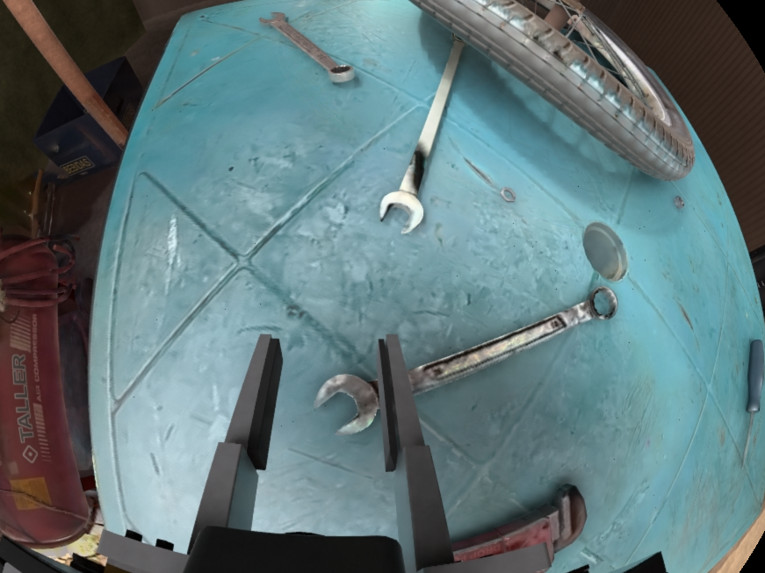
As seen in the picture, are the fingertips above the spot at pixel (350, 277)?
no
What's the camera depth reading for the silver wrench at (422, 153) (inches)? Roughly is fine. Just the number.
8
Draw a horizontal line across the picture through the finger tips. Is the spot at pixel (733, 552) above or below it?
below
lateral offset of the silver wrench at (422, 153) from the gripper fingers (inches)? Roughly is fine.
right 2
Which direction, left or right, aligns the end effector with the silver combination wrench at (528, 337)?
right
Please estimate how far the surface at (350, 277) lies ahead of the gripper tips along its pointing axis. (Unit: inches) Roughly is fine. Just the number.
3
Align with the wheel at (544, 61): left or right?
right
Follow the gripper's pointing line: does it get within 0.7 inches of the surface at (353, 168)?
no
